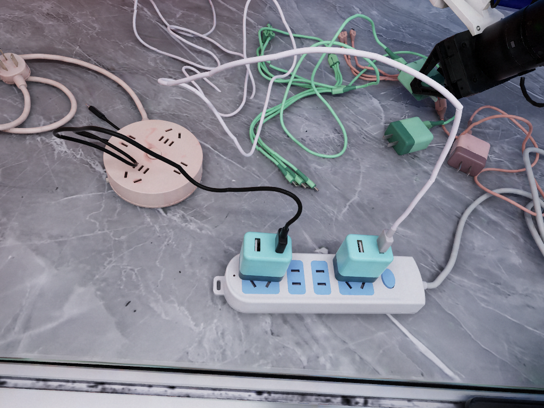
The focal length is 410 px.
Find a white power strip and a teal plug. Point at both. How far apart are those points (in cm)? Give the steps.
White power strip: at (304, 279), depth: about 37.2 cm
Teal plug: at (348, 267), depth: about 35.1 cm
Difference in the image plane: about 4.0 cm
Depth difference = 37.2 - 35.1 = 2.1 cm
Total distance = sqrt(difference in the image plane^2 + depth difference^2) = sqrt(4.0^2 + 2.1^2) = 4.5 cm
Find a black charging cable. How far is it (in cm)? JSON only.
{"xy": [119, 135], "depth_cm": 26.2}
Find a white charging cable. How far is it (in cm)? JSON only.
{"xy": [167, 82], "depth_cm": 32.7}
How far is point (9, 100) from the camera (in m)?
0.47
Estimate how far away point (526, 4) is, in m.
0.84
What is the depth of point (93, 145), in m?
0.34
